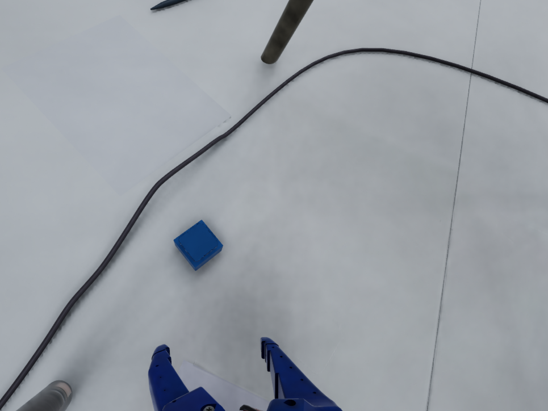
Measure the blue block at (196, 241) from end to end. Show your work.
Physical size ≈ 3.4 cm
Edge pixels: (186, 229), (210, 259)
Size in the image = √((210 - 186)² + (259 - 229)²) = 38 px
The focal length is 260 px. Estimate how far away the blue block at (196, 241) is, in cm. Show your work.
Depth = focal length × physical size / size in the image = 260 × 3.4 / 38 = 23.3 cm
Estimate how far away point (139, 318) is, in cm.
22.4
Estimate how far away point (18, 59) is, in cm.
29.8
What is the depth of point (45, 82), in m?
0.292
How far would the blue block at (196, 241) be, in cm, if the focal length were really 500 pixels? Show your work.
Depth = focal length × physical size / size in the image = 500 × 3.4 / 38 = 44.7 cm
